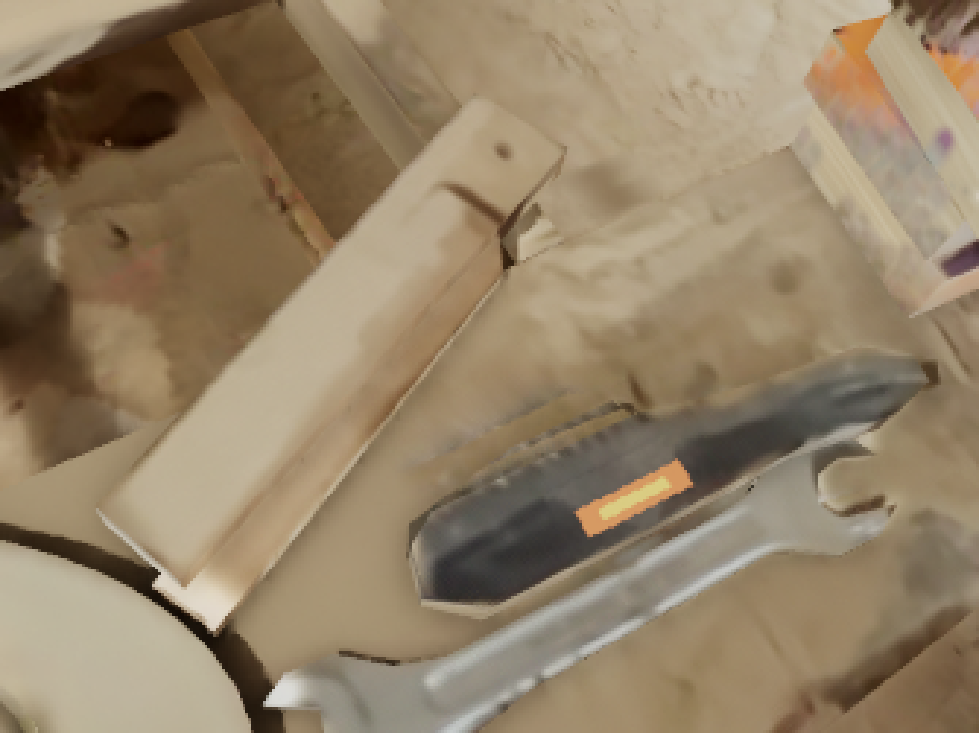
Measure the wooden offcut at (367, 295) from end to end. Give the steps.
Actual size ≈ 25.2 cm
Edge pixels: (136, 551), (524, 123)
Size in the image = √((524 - 136)² + (551 - 123)²) = 578 px
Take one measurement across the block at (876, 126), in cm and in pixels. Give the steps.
Actual size ≈ 11.5 cm
Edge pixels: (837, 29), (929, 259)
Size in the image = √((929 - 837)² + (259 - 29)²) = 248 px
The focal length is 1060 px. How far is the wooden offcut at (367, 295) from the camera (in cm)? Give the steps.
Depth = focal length · actual size / size in the image = 1060 · 25.2 / 578 = 46.2 cm
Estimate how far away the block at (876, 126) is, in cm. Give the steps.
Depth = focal length · actual size / size in the image = 1060 · 11.5 / 248 = 49.2 cm
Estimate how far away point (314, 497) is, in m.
0.415
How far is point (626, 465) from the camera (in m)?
0.432
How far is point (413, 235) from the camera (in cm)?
46.3
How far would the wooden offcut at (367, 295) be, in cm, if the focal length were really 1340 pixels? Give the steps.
Depth = focal length · actual size / size in the image = 1340 · 25.2 / 578 = 58.4 cm
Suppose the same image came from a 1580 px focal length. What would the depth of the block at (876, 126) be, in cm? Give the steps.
Depth = focal length · actual size / size in the image = 1580 · 11.5 / 248 = 73.3 cm
